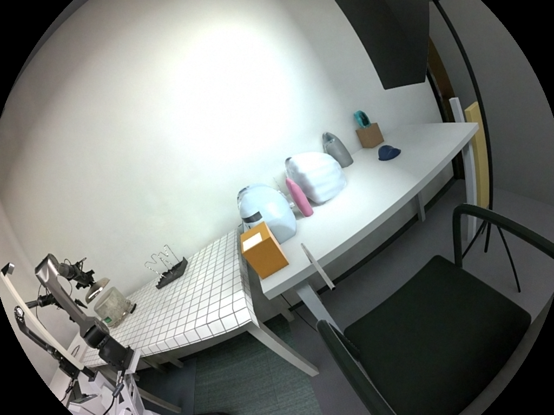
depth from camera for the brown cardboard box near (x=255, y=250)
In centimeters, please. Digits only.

51.4

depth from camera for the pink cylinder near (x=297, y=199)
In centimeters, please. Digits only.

72.4

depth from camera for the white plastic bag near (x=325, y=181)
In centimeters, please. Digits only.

75.3

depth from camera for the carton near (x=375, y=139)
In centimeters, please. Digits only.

99.6

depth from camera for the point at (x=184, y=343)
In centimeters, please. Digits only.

47.0

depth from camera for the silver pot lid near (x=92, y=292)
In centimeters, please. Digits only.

63.3

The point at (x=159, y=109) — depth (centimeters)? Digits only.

81.3

